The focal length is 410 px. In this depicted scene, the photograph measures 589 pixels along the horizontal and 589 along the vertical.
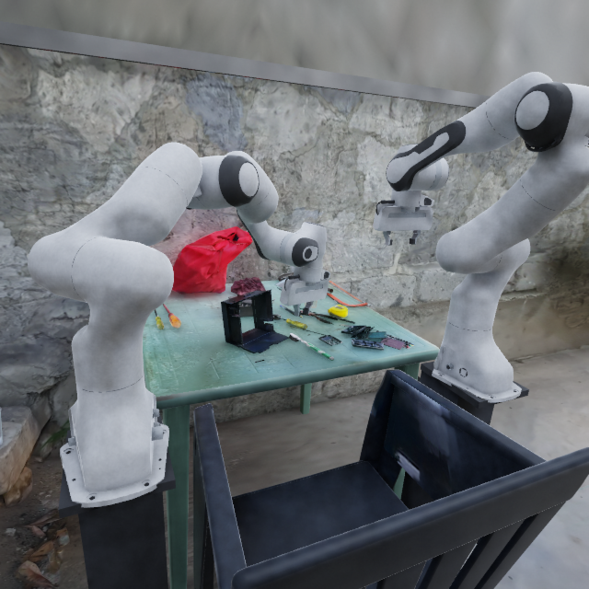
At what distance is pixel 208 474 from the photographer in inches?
27.82

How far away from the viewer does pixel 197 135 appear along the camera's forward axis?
1.609 metres

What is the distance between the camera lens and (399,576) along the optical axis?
610 mm

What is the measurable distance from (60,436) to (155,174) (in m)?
1.486

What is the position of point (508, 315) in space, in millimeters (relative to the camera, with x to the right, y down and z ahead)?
(1382, 134, 2670)

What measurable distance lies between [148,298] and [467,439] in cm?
73.2

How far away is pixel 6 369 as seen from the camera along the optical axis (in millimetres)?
1569

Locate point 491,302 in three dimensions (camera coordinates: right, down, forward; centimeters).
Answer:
(48.1, 1.9, 100.8)

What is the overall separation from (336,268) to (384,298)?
0.366m

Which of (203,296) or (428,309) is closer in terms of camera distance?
(203,296)

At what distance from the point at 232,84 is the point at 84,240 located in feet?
3.971

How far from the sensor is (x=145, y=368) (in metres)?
1.065

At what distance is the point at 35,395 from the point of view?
163.9 centimetres

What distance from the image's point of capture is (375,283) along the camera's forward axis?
7.163 ft

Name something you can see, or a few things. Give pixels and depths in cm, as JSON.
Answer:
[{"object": "black plastic housing", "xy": [255, 336], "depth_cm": 128.2}, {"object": "black chair", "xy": [430, 436], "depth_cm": 99.7}, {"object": "red bag", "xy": [213, 248], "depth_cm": 152.6}]

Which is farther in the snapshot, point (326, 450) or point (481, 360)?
point (326, 450)

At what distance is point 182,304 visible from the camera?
153.9 centimetres
